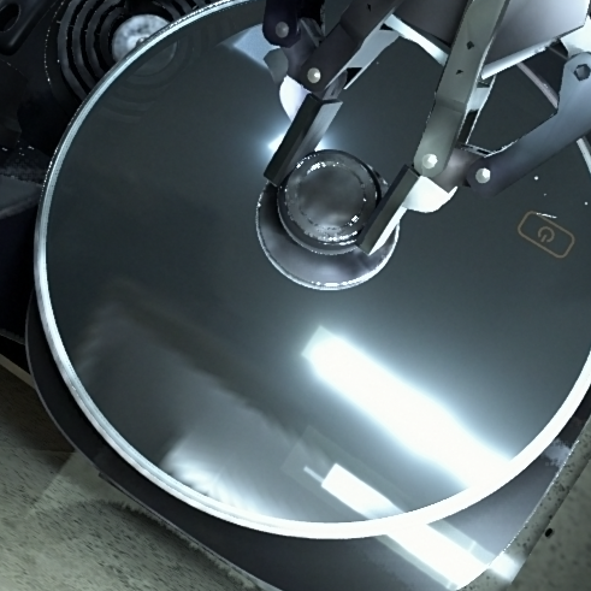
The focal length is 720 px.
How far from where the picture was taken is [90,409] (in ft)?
1.007

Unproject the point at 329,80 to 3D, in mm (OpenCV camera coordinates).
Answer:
(12, -76, 264)

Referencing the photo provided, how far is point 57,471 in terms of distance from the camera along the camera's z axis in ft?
1.337

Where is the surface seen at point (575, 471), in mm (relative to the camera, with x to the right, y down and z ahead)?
(238, 149, 590)

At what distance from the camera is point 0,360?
2.920ft

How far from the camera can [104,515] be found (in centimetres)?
38.1

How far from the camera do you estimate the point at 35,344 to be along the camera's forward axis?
0.325 m

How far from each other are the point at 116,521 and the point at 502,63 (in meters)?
0.296

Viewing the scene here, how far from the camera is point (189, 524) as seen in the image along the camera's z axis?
30.2cm

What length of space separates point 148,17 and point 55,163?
0.343 meters

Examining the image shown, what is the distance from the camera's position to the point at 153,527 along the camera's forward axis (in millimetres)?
428

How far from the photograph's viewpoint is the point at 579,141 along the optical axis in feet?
1.117

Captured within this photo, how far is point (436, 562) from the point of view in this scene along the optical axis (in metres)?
0.296

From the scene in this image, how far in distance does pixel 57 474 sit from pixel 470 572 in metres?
0.234

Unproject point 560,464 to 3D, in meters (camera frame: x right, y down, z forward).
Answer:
(0.117, 0.074, 0.308)
